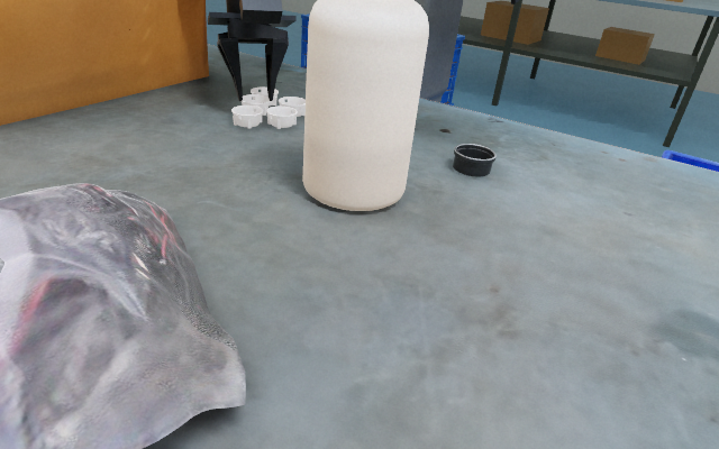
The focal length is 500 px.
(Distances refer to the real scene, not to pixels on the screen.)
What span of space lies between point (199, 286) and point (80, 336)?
0.097m

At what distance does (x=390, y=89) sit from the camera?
39.9 centimetres

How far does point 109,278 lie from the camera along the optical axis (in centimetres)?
27.0

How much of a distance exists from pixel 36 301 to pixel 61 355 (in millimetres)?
37

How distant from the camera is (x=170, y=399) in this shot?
22.8cm

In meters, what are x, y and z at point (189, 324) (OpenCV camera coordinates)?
(-0.097, 0.057, 0.283)

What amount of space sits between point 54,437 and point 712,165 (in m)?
1.469

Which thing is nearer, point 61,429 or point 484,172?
point 61,429

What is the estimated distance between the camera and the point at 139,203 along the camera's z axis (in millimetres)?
373

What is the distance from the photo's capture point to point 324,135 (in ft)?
1.396

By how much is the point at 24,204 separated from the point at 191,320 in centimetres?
13.3

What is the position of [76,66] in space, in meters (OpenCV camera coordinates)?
(-0.342, -0.191, 0.601)

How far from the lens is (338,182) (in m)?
0.439

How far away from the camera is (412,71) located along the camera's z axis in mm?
405

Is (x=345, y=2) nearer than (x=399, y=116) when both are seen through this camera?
Yes

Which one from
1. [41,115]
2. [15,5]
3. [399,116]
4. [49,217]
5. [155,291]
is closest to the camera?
[155,291]

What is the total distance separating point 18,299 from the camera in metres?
0.248
